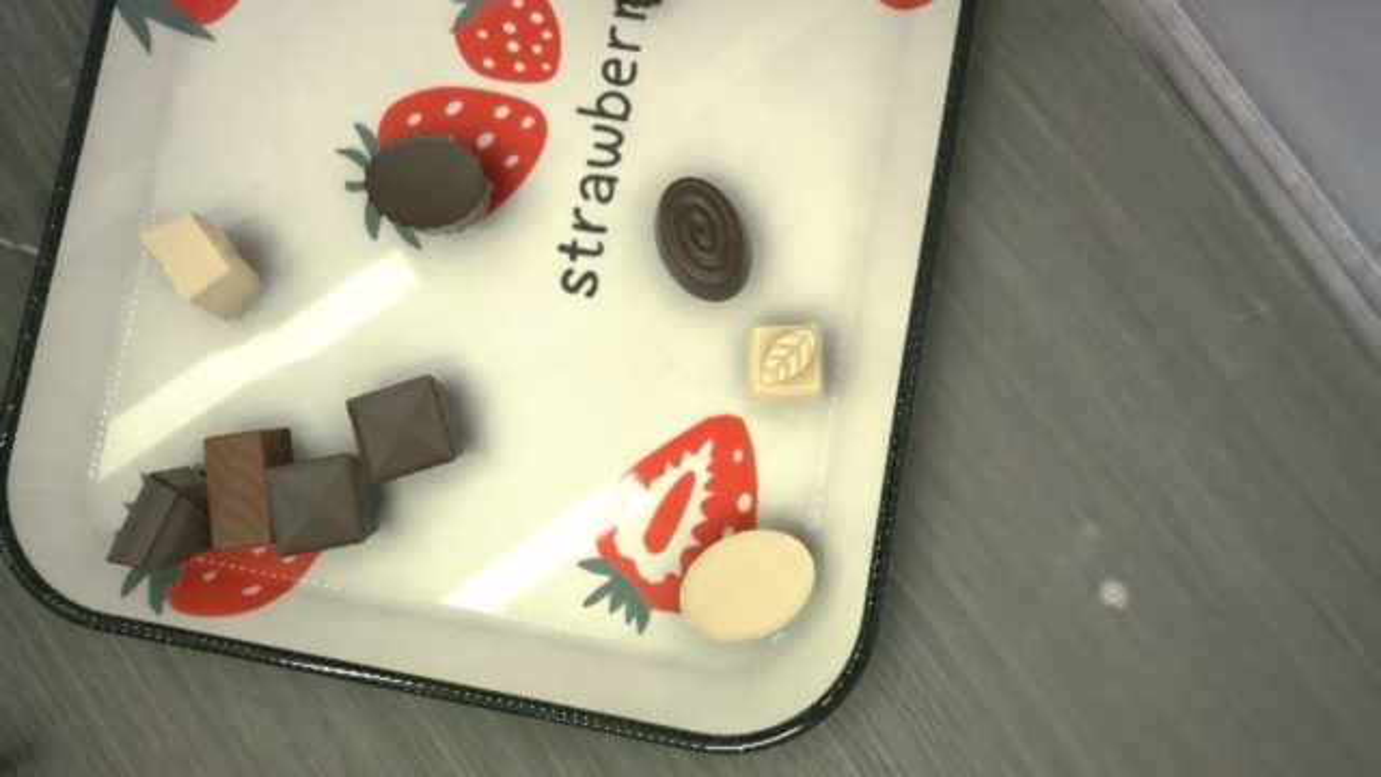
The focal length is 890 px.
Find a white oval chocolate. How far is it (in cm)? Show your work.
Location: (745, 594)
Edge pixels: (699, 633), (795, 537)
Size in pixels = sqrt((795 - 699)^2 + (633 - 537)^2) = 136 px
Actual size: about 3.8 cm
Distance = focal length * actual size / size in pixels = 890 * 3.8 / 136 = 24.9 cm
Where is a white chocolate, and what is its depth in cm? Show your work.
Location: (195, 260)
Edge pixels: (175, 284), (226, 239)
Size in pixels = sqrt((226 - 175)^2 + (284 - 239)^2) = 68 px
Actual size: about 2.0 cm
Distance = focal length * actual size / size in pixels = 890 * 2.0 / 68 = 26.2 cm
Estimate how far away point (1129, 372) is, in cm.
26.6
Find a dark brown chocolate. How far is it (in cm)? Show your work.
Location: (152, 521)
Edge pixels: (152, 473), (160, 567)
Size in pixels = sqrt((160 - 152)^2 + (567 - 473)^2) = 94 px
Actual size: about 2.7 cm
Distance = focal length * actual size / size in pixels = 890 * 2.7 / 94 = 25.6 cm
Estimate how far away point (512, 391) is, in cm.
27.2
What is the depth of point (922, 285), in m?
0.252
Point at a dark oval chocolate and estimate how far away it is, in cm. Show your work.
Location: (430, 182)
Edge pixels: (365, 183), (487, 183)
Size in pixels = 487 - 365 = 122 px
Actual size: about 3.6 cm
Distance = focal length * actual size / size in pixels = 890 * 3.6 / 122 = 26.3 cm
